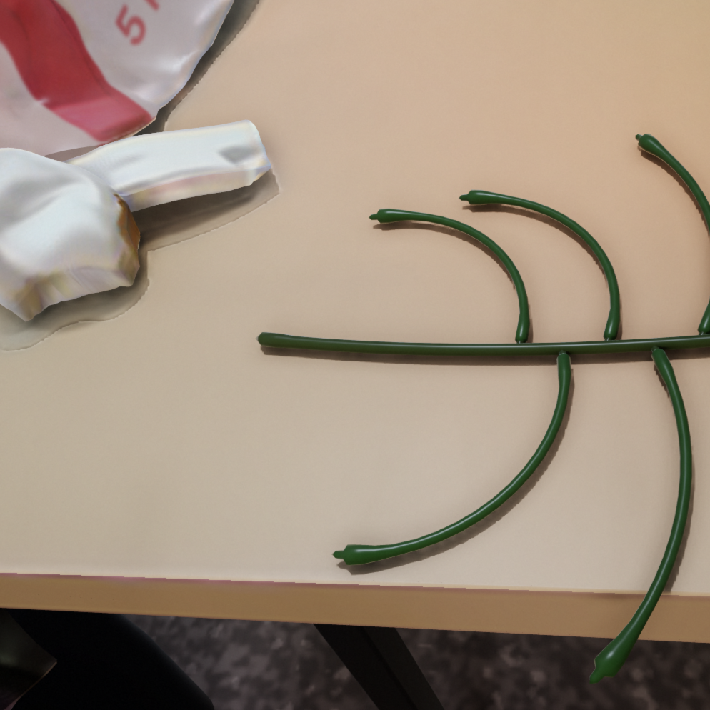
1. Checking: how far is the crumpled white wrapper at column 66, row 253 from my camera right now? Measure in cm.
19.7 cm
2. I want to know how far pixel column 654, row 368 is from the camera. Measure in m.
0.152 m
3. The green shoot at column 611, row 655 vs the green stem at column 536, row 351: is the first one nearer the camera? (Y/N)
Y
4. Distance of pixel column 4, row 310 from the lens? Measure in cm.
22.0 cm
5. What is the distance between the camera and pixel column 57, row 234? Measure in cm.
19.6 cm
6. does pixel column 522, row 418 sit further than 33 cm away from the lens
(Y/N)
N
